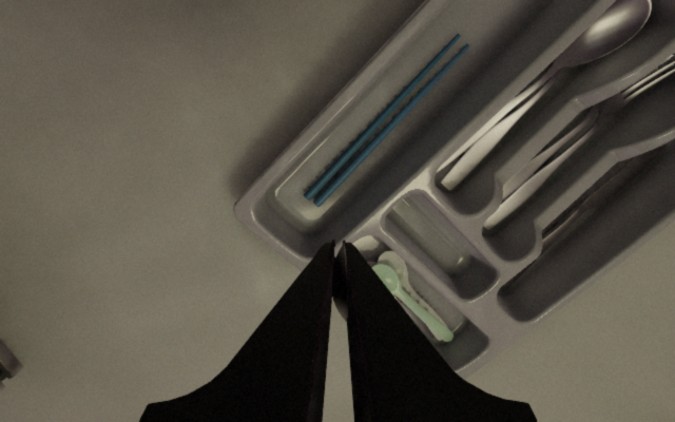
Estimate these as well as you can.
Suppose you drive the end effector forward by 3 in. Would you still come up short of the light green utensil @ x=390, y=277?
yes
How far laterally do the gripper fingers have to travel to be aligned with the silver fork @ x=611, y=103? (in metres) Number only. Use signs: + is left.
-0.24
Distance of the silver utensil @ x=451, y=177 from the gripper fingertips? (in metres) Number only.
0.23
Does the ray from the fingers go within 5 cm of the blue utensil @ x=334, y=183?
no
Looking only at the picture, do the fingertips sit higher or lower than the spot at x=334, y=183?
lower
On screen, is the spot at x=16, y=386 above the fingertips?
no
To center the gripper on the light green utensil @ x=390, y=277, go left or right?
right
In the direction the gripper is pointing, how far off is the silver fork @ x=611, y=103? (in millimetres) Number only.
219
